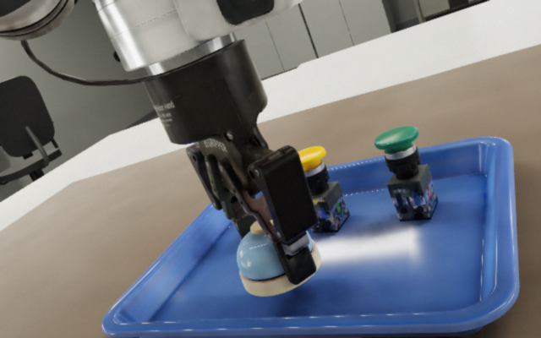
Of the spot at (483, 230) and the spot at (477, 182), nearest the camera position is the spot at (483, 230).
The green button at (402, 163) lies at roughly 0.421 meters from the camera.
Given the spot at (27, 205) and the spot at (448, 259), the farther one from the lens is the spot at (27, 205).
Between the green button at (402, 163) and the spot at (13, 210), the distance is 1.099 meters.
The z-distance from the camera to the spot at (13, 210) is 1.226 meters.
